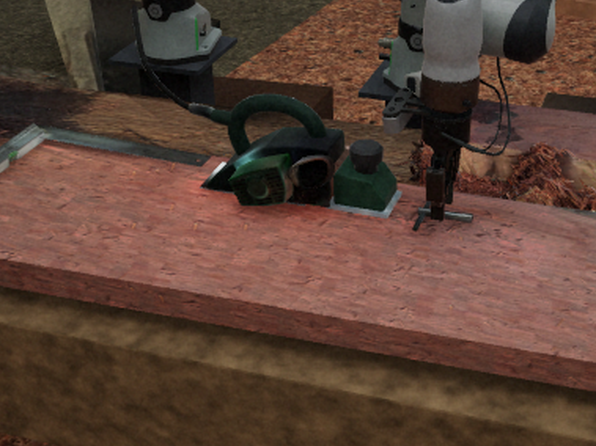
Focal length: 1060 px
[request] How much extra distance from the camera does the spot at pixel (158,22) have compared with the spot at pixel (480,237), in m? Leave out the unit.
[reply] 0.81
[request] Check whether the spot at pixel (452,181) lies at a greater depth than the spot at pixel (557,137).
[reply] no
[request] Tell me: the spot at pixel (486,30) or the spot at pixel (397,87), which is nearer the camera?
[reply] spot at pixel (486,30)
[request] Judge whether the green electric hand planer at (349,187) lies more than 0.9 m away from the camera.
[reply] yes
